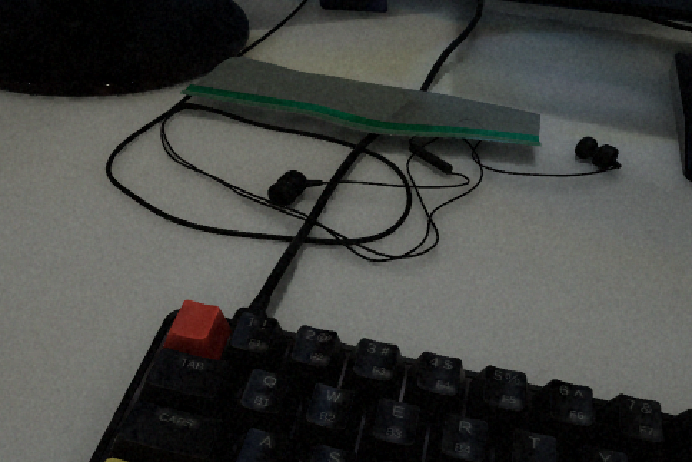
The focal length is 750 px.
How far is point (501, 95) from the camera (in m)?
0.476
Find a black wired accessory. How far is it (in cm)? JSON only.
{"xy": [591, 148], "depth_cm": 40.6}
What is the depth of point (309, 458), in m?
0.204
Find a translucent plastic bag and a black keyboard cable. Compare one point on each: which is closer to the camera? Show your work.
Translucent plastic bag: pixel (318, 99), depth ≈ 43.2 cm
Black keyboard cable: pixel (260, 303), depth ≈ 27.1 cm
Compare the depths: 27.1 < 43.2
Closer: black keyboard cable
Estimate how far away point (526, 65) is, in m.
0.518
